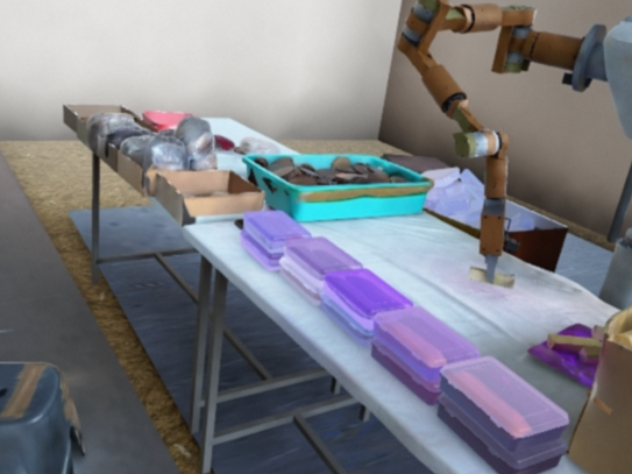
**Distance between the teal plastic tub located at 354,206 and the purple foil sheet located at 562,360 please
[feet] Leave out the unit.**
2.3

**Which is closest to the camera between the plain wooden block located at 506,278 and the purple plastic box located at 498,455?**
purple plastic box

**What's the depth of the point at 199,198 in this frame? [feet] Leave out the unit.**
4.8

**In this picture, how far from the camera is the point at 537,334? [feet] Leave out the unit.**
3.8

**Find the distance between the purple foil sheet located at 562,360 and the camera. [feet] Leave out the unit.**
3.5

